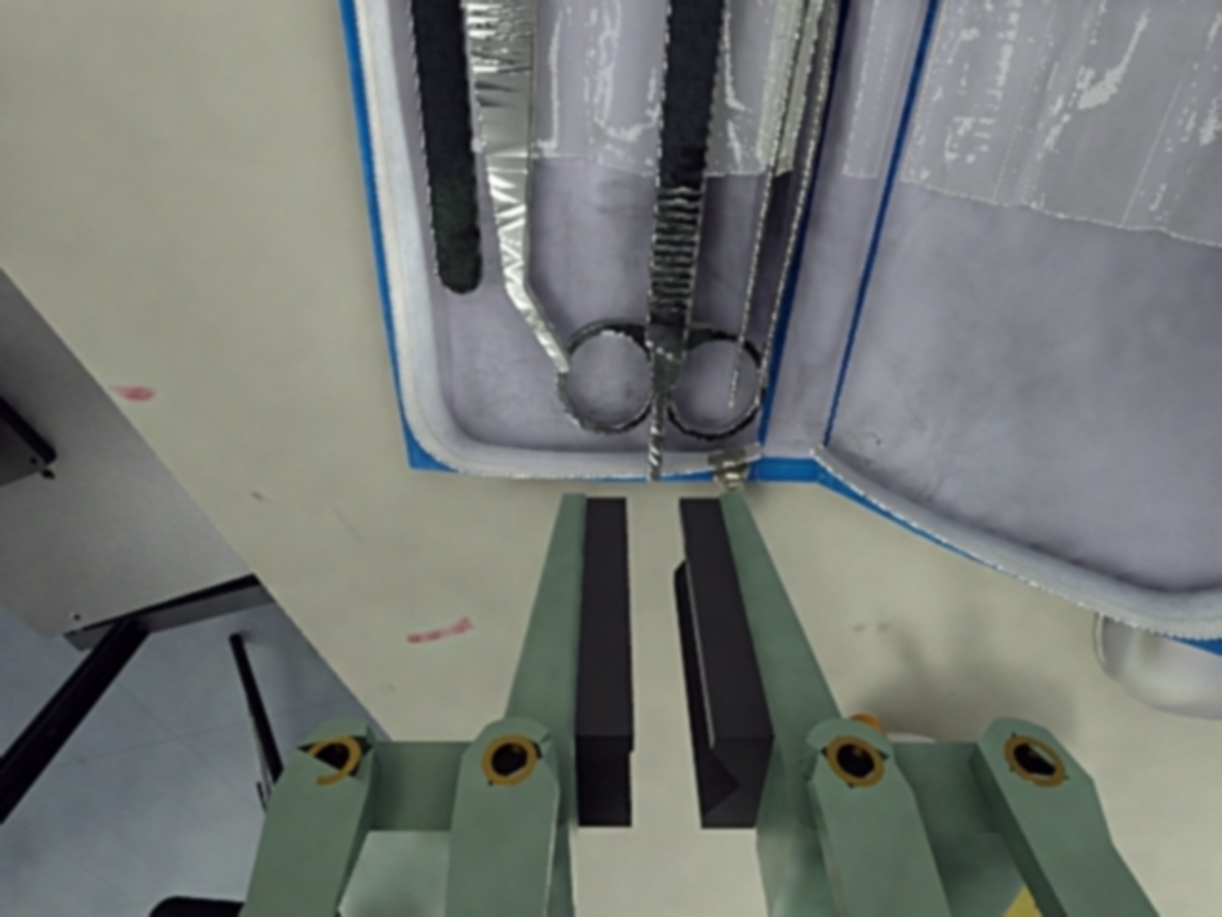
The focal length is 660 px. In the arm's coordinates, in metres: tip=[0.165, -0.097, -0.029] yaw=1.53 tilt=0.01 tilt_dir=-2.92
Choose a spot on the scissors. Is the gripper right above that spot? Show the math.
Scissors: pixel (610, 426)
Going straight down, the gripper lands at: (644, 449)
Offset right in the image ≈ -0.008 m
Offset up in the image ≈ 0.009 m
Image right, in the arm's axes = (cos(yaw), sin(yaw)) = (cos(1.53), sin(1.53)) = (0.041, 0.999)
Image up, in the arm's axes = (-sin(yaw), cos(yaw)) = (-0.999, 0.041)
Move = offset right × image right + offset up × image up = -0.008 × (0.041, 0.999) + 0.009 × (-0.999, 0.041) = (-0.009, -0.008) m
New position = tip + move = (0.165, -0.097) + (-0.009, -0.008) = (0.156, -0.105) m
Length of the move = √((-0.009)² + (-0.008)²) = 0.012 m
Lined up (within 0.02 m)? 0.012 < 0.02, so yes
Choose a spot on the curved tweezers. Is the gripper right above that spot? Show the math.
Curved tweezers: pixel (510, 44)
Going straight down, the gripper lands at: (644, 449)
Offset right in the image ≈ -0.023 m
Offset up in the image ≈ 0.081 m
Image right, in the arm's axes = (cos(yaw), sin(yaw)) = (cos(1.53), sin(1.53)) = (0.041, 0.999)
Image up, in the arm's axes = (-sin(yaw), cos(yaw)) = (-0.999, 0.041)
Move = offset right × image right + offset up × image up = -0.023 × (0.041, 0.999) + 0.081 × (-0.999, 0.041) = (-0.082, -0.020) m
New position = tip + move = (0.165, -0.097) + (-0.082, -0.020) = (0.083, -0.117) m
Length of the move = √((-0.082)² + (-0.020)²) = 0.084 m
Lined up (within 0.02 m)? 0.084 ≥ 0.02, so no
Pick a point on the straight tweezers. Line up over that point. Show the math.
Straight tweezers: pixel (806, 134)
Going straight down, the gripper lands at: (644, 449)
Offset right in the image ≈ 0.026 m
Offset up in the image ≈ 0.068 m
Image right, in the arm's axes = (cos(yaw), sin(yaw)) = (cos(1.53), sin(1.53)) = (0.041, 0.999)
Image up, in the arm's axes = (-sin(yaw), cos(yaw)) = (-0.999, 0.041)
Move = offset right × image right + offset up × image up = 0.026 × (0.041, 0.999) + 0.068 × (-0.999, 0.041) = (-0.067, 0.029) m
New position = tip + move = (0.165, -0.097) + (-0.067, 0.029) = (0.098, -0.068) m
Length of the move = √((-0.067)² + 0.029²) = 0.073 m
Lined up already (within 0.02 m)? 0.073 ≥ 0.02, so no
